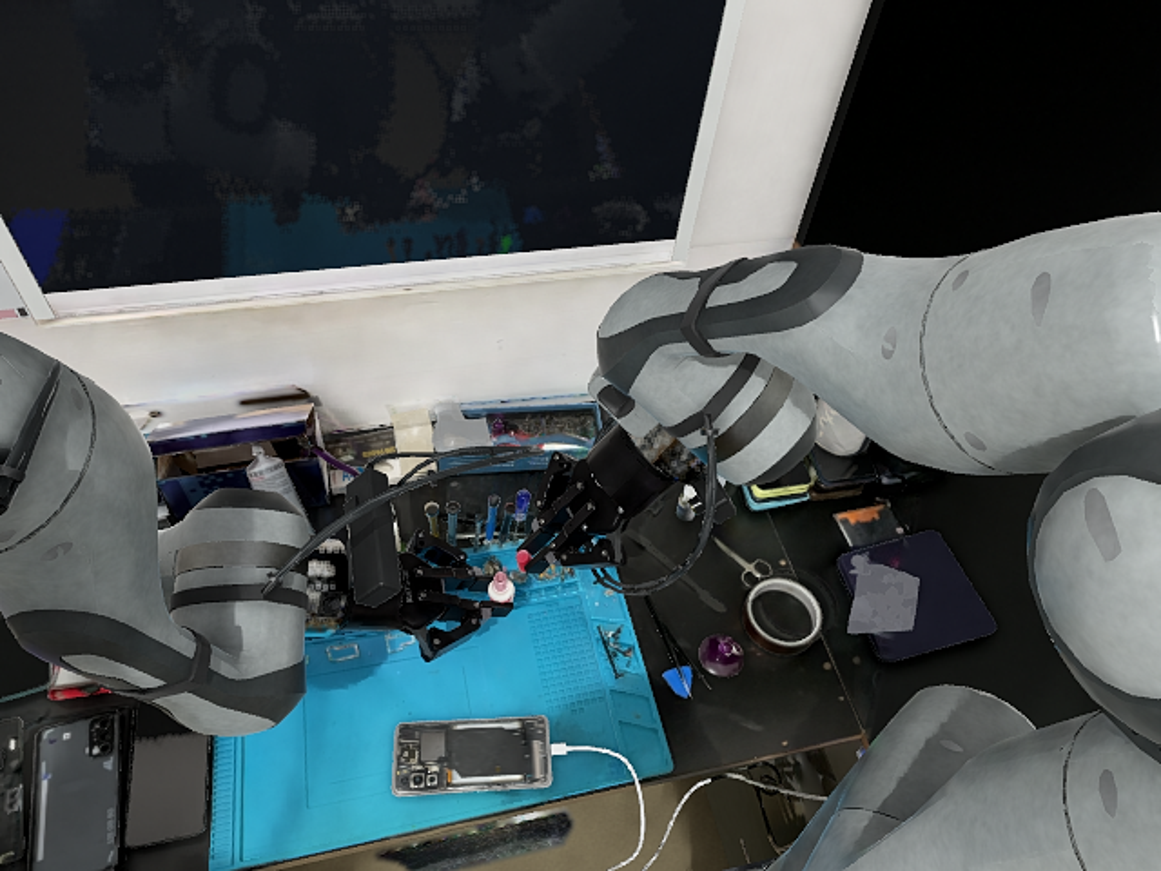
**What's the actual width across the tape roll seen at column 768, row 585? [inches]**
3.5 in

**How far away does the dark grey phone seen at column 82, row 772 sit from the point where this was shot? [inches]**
32.9 in

